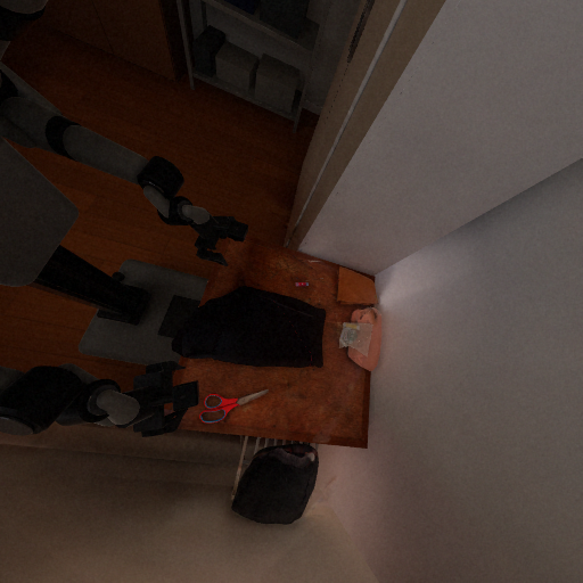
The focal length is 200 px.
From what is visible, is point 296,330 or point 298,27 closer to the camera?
point 296,330

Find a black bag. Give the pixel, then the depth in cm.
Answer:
[262,483], 60.5 cm

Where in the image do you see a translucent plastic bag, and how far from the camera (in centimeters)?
[360, 334], 70.4 centimeters

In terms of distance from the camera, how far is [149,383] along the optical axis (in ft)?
1.300

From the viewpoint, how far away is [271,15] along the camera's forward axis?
128.4cm

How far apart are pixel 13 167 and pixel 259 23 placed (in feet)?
6.237

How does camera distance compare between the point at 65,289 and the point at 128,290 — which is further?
the point at 128,290

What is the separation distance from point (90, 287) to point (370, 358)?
0.934 meters

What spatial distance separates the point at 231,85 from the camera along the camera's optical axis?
1665mm

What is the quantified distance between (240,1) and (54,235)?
1.973 m

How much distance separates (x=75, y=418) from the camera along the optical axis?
0.899 ft

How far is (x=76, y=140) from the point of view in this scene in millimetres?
344

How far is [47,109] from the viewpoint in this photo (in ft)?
1.119

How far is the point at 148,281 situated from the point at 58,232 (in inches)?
28.01

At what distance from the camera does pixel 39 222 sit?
0.309 metres

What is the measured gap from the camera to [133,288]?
0.881 metres

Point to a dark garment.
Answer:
[240, 315]

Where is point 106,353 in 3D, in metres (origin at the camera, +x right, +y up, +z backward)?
(-0.798, -0.268, -0.861)

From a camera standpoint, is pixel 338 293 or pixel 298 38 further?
pixel 298 38

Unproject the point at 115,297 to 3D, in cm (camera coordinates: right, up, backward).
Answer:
(-64.7, -2.3, -73.4)
